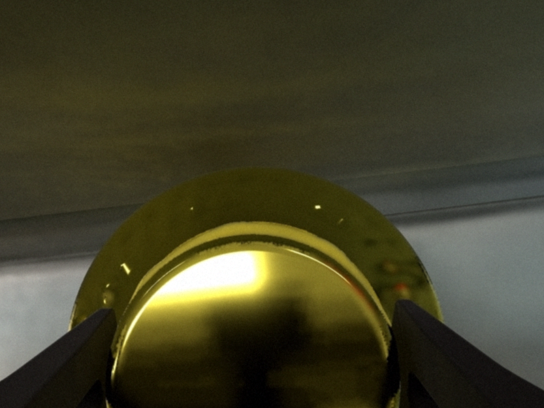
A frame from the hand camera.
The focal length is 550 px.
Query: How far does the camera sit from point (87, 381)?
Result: approximately 0.096 metres
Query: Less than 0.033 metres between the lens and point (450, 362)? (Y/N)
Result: N
